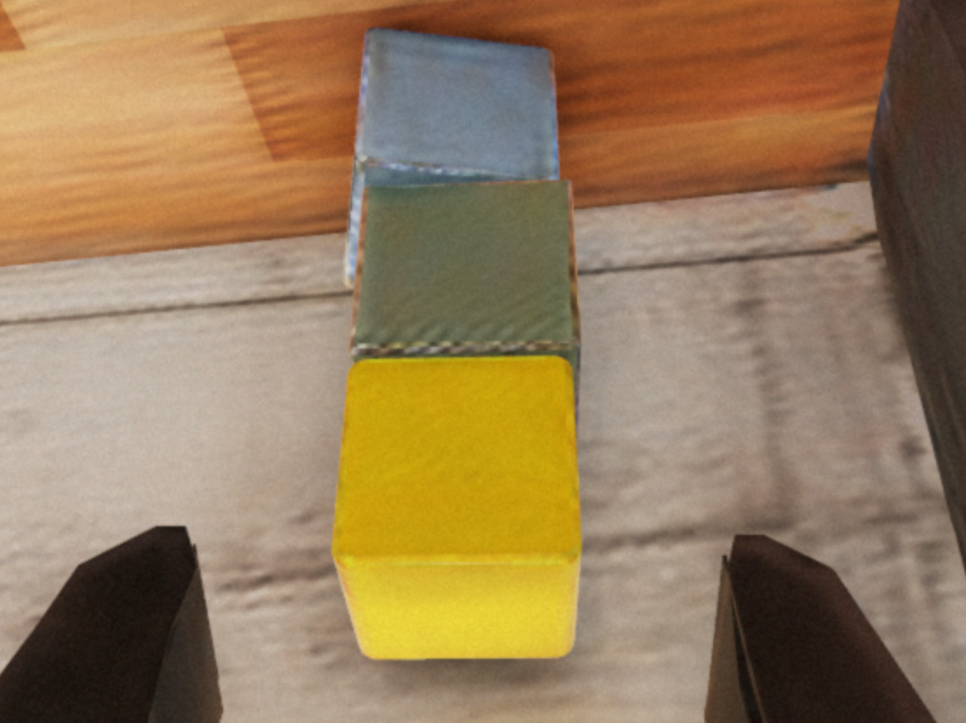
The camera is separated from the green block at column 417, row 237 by 0.163 m.
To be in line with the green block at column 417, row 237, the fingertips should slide 0.006 m left.
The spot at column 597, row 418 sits 0.070 m from the gripper's fingertips.
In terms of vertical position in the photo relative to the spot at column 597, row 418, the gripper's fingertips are further down.
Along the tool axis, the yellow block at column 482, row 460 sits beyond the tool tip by 0.022 m.
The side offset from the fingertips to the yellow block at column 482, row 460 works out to 0.002 m right.
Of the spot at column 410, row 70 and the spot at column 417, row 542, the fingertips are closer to the spot at column 417, row 542.
